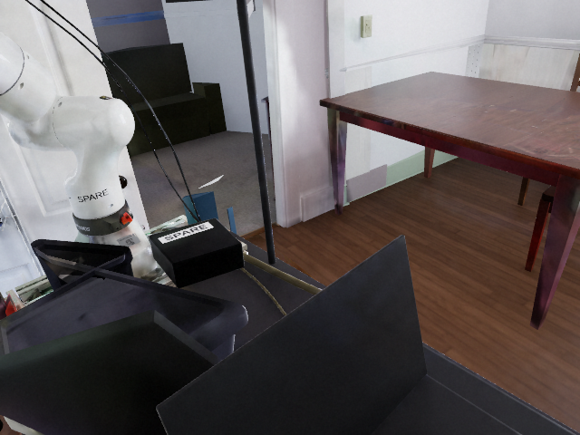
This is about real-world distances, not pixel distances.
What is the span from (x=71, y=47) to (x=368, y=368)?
1.324m

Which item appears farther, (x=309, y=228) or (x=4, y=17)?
(x=309, y=228)

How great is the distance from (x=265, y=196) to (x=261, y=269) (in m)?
0.194

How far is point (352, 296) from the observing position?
46.9 centimetres

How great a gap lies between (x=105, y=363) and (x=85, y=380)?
2.3 cm

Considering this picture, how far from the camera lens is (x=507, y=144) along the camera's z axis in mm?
1677

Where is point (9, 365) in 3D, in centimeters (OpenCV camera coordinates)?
(-24.4, 12.9, 36.5)

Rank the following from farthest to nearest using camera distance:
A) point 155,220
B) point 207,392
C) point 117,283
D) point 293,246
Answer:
1. point 155,220
2. point 293,246
3. point 117,283
4. point 207,392

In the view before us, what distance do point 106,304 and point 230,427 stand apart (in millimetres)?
393

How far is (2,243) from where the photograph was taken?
4.797 ft

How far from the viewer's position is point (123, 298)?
69.5 centimetres

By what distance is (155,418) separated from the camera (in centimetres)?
48.0

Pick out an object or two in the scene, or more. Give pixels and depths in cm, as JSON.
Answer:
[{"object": "box", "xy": [202, 242], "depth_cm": 73.4}]

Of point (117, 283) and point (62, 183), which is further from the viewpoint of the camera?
point (62, 183)

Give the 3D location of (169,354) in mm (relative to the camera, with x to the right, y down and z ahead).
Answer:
(-130, 149, 455)

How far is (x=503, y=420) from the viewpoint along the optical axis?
540 millimetres

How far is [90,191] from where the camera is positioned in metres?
0.877

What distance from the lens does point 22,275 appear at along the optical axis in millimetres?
1546
